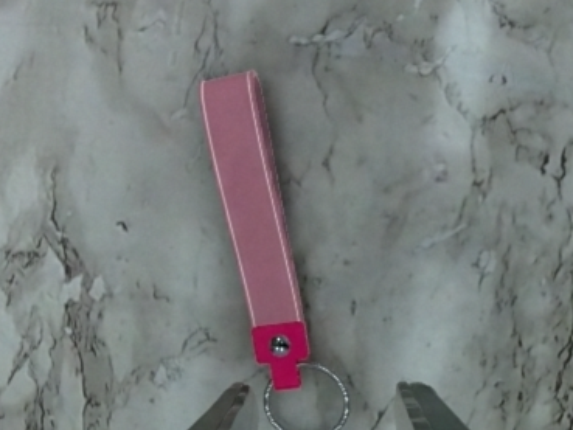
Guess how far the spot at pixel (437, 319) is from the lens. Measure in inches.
approximately 7.7 inches
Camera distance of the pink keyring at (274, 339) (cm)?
approximately 19.5 centimetres
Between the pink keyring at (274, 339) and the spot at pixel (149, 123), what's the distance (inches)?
approximately 3.3 inches
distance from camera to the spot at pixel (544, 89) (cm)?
approximately 18.9 centimetres
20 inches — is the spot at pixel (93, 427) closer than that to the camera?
yes
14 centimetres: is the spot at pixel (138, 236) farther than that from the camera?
yes
